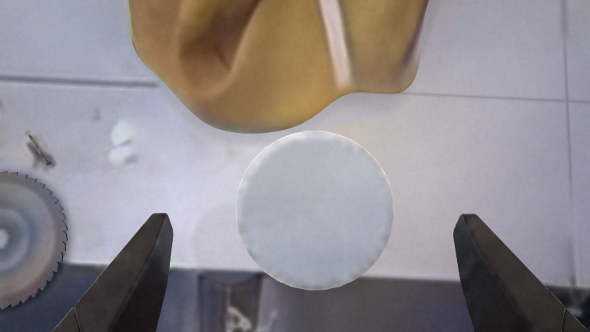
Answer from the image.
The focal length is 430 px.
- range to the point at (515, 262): 10.8 centimeters
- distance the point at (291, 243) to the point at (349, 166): 3.4 centimeters
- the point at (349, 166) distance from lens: 15.5 centimeters
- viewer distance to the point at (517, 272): 10.5 centimeters
